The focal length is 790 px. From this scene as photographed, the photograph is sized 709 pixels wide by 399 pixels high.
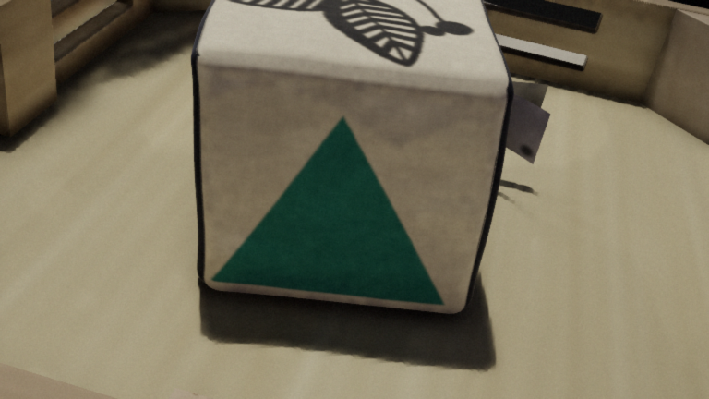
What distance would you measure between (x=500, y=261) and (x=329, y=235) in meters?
0.07

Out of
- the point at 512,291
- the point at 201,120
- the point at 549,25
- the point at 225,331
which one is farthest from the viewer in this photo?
the point at 549,25

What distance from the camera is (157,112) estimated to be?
30.5 centimetres

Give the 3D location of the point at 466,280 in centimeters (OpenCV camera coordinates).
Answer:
(3.2, 2.3, 22.6)

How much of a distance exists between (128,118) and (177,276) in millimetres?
91

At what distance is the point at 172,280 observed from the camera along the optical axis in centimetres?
23.0

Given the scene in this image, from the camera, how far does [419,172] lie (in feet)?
0.67

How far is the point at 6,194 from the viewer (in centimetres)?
25.1

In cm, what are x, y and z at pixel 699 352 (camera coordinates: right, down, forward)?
(10.4, 4.6, 23.9)

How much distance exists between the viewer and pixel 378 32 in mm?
200

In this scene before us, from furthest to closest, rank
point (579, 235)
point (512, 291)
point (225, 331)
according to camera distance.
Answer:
1. point (579, 235)
2. point (512, 291)
3. point (225, 331)

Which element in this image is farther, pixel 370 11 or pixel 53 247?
pixel 53 247

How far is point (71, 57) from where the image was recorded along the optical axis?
1.033ft

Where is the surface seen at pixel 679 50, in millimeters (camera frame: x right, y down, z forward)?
(145, -67, 355)

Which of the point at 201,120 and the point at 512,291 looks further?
the point at 512,291

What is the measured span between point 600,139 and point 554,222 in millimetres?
75

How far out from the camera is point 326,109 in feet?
0.64

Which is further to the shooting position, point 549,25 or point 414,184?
point 549,25

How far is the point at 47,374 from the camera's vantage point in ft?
0.64

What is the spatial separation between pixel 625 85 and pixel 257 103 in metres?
0.24

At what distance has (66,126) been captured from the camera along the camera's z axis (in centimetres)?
28.7

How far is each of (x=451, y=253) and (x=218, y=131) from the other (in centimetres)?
7.2
